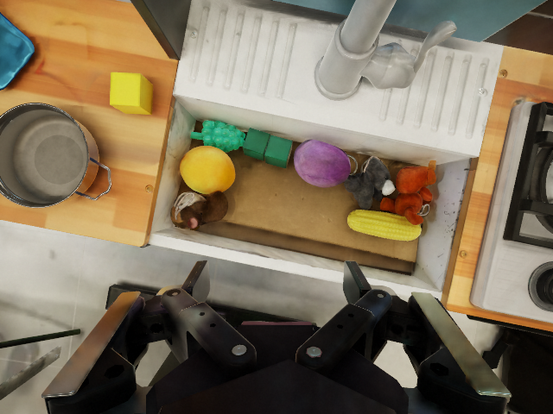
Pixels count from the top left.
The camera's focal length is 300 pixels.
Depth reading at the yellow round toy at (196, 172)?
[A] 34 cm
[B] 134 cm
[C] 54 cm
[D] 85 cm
[A]
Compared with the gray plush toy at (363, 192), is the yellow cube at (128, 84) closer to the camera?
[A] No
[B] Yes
[B]
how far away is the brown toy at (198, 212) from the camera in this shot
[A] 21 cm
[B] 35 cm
[B]
